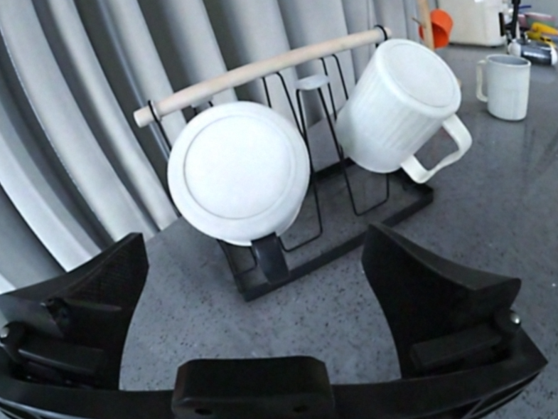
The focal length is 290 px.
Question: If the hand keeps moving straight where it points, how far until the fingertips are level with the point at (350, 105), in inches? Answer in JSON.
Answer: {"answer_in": 5.3}

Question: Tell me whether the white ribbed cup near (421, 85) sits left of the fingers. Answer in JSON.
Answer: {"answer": false}

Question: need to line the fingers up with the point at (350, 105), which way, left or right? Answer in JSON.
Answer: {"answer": "right"}

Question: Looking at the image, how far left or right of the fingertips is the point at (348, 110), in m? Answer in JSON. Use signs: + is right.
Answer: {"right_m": 0.082}

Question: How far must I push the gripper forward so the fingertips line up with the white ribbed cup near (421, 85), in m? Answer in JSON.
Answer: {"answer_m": 0.081}

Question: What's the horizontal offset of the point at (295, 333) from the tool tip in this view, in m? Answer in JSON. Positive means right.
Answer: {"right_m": 0.030}

